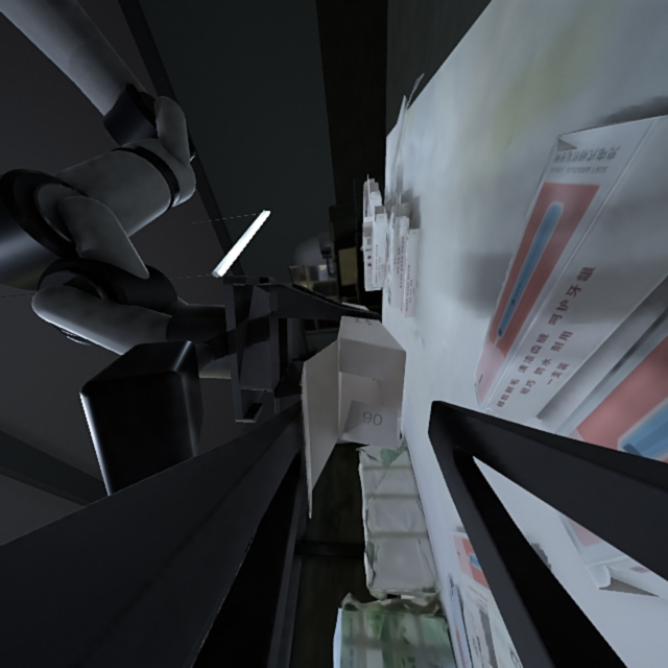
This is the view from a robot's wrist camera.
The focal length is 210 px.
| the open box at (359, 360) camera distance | 9.0 cm |
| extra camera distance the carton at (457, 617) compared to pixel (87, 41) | 7.6 cm |
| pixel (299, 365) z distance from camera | 19.3 cm |
